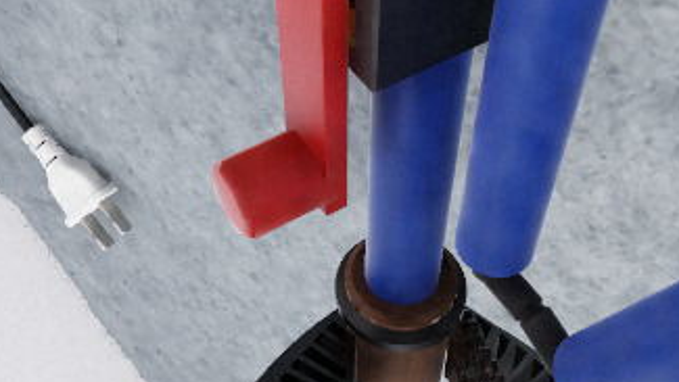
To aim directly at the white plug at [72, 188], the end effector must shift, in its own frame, down.
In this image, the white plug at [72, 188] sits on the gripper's left.
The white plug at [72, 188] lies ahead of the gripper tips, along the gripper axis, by 164 mm.
